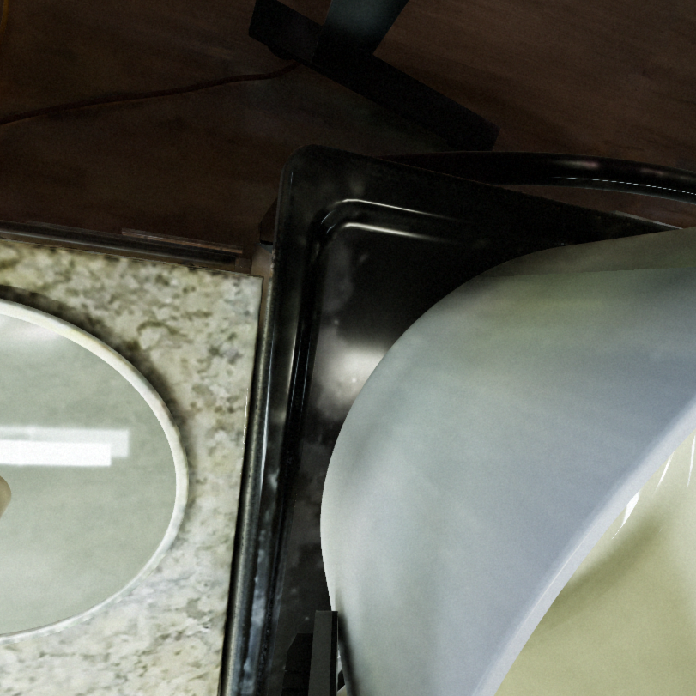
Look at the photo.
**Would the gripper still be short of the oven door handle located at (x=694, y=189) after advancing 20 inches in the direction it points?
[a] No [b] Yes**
[a]

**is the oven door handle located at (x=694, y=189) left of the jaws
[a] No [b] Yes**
[a]

